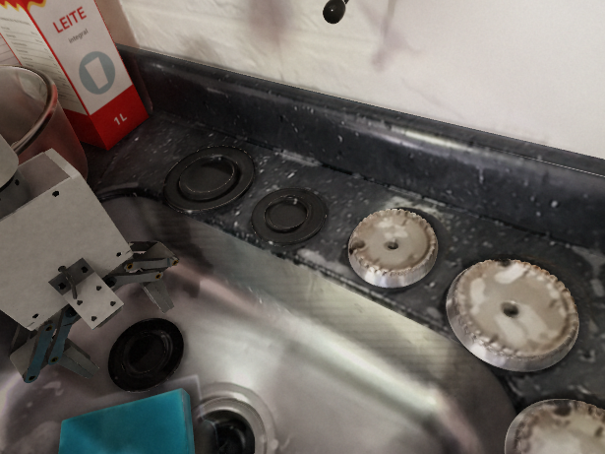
is the large black disc @ (x=190, y=192) nearer to camera compared to the black faucet handle @ (x=331, y=9)
True or false?
False
please estimate depth for point (x=280, y=355)
Tell me briefly.
That's 42.8 cm.
How far off is point (x=204, y=155) from whoever took this picture? Tell me briefly.
Looks like 44.4 cm.
in the picture how much farther away point (x=189, y=105) is than point (x=466, y=291)
Tell me briefly.
18.1 cm, approximately.
How far into the scene is the small black disc @ (x=279, y=227), counting from the camera? Tell me briefly.
Close to 36.6 cm.
quick check: point (x=182, y=68) or point (x=31, y=171) closer to cam? Tell me briefly.
point (x=31, y=171)
So how far is the black faucet handle @ (x=331, y=9) from the large black disc @ (x=190, y=192)? Tell me briefly.
Roughly 24.1 cm.
Would point (x=237, y=173) be more than 70 cm from the camera in this shot? True or false?
False
